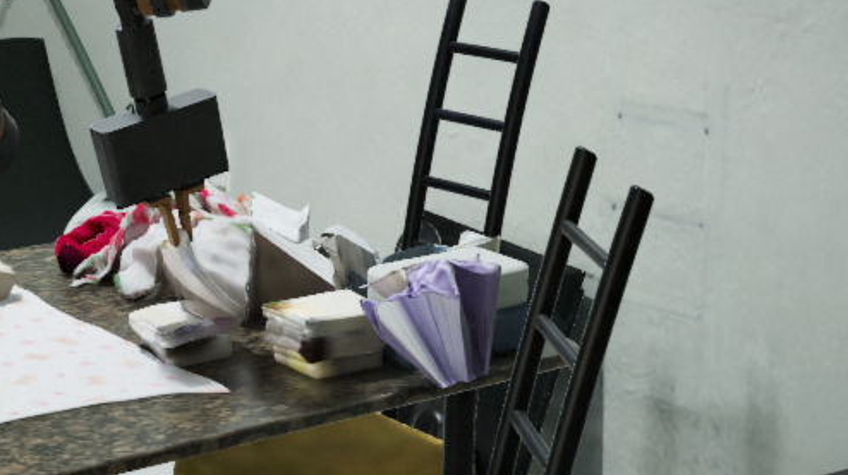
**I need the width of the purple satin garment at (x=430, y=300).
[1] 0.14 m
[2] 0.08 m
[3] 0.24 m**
[1] 0.14 m

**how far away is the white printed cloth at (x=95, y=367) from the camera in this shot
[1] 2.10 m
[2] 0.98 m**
[1] 2.10 m

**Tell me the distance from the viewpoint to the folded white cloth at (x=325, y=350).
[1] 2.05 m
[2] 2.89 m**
[1] 2.05 m

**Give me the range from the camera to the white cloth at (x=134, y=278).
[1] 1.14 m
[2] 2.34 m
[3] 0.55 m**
[2] 2.34 m

